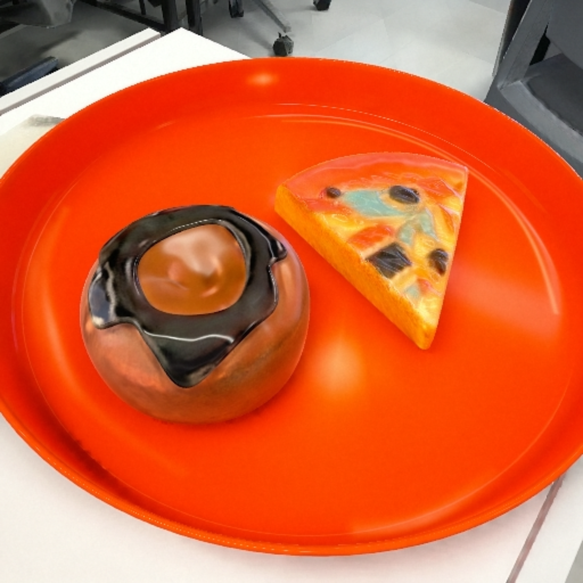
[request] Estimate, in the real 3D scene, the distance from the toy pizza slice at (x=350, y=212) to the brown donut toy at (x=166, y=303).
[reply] 0.063 m.
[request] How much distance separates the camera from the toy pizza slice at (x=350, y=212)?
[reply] 0.159 m.
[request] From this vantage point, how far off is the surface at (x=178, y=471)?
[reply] 0.125 m.
